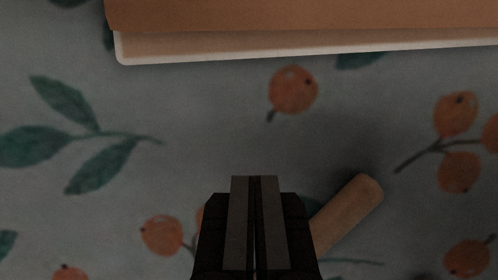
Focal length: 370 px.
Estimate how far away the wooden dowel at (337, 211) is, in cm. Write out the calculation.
Actual size ≈ 1.6 cm
Edge pixels: (328, 201), (352, 227)
Size in the image = √((352 - 328)² + (227 - 201)²) = 35 px
Depth = focal length · actual size / size in the image = 370 · 1.6 / 35 = 16.9 cm
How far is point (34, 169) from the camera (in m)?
0.183
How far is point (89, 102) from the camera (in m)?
0.173
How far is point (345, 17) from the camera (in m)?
0.150
